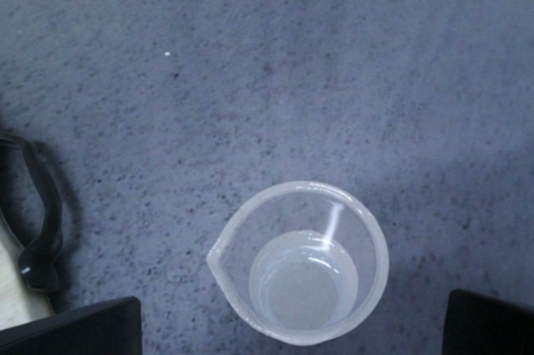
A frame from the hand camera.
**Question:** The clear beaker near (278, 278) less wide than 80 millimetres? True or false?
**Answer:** True.

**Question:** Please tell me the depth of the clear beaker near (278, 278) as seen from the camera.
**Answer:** Roughly 4.8 inches.

